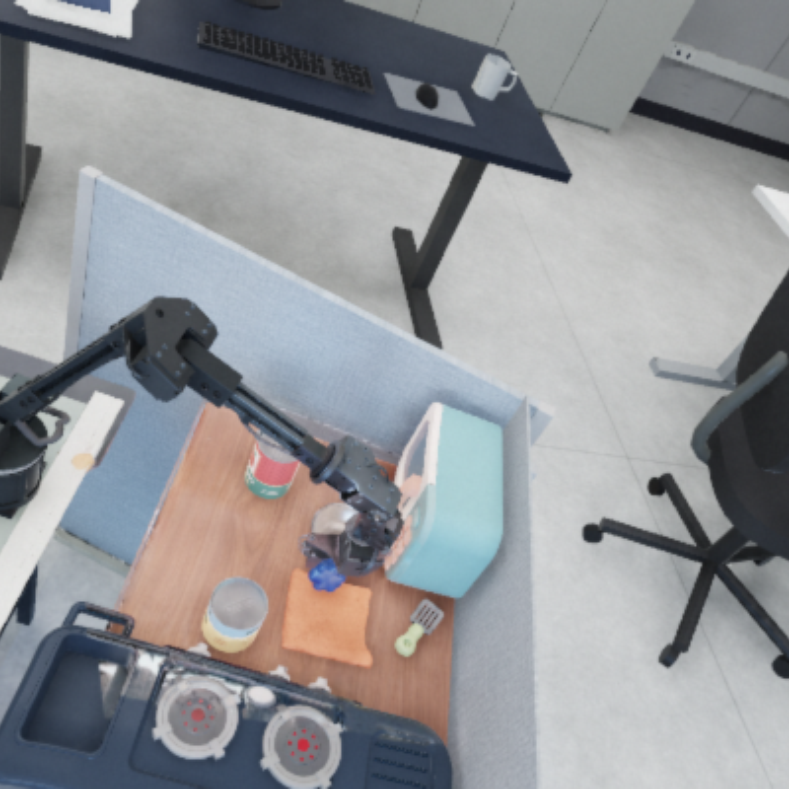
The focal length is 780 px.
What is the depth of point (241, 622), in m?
0.860
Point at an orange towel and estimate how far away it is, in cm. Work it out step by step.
Pixel: (310, 624)
Edges: (286, 607), (364, 626)
Span in pixels = √((364 − 286)² + (626 − 607)²) = 80 px
Physical span ≈ 10.0 cm
Distance = focal length × physical span ÷ span in pixels = 780 × 10.0 ÷ 80 = 97.5 cm
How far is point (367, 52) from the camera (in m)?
2.129
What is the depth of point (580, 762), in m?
1.694
